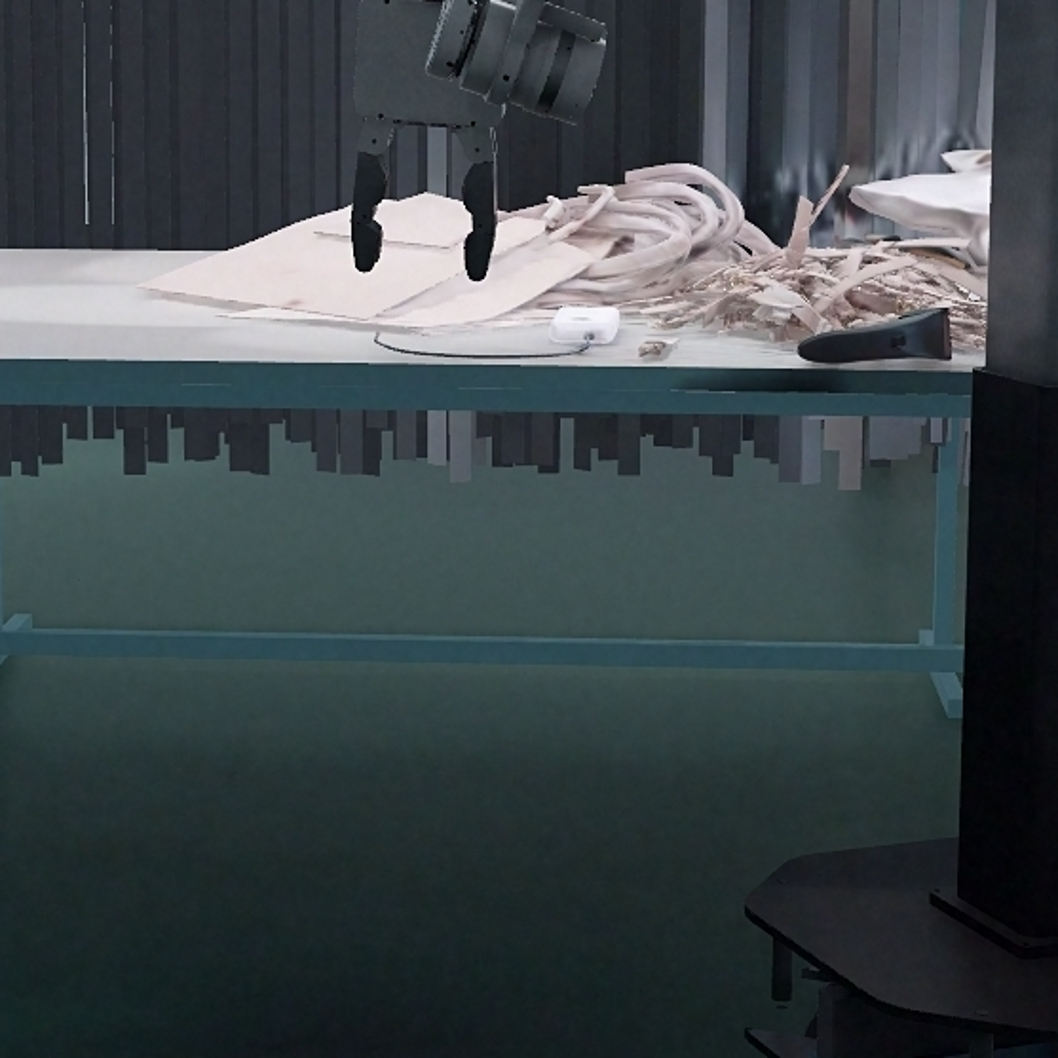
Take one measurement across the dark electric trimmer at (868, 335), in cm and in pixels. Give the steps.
Real size: about 16.2 cm
Edge pixels: (805, 338), (951, 333)
Size in pixels = sqrt((951 - 805)^2 + (338 - 333)^2) = 146 px
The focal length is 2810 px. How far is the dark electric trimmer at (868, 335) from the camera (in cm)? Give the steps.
Depth = focal length * real size / size in pixels = 2810 * 16.2 / 146 = 311.8 cm
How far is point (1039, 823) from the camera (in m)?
2.56
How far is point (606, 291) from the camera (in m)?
3.43
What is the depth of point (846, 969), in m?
2.53
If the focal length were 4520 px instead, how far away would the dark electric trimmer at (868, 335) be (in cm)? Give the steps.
Depth = focal length * real size / size in pixels = 4520 * 16.2 / 146 = 501.5 cm
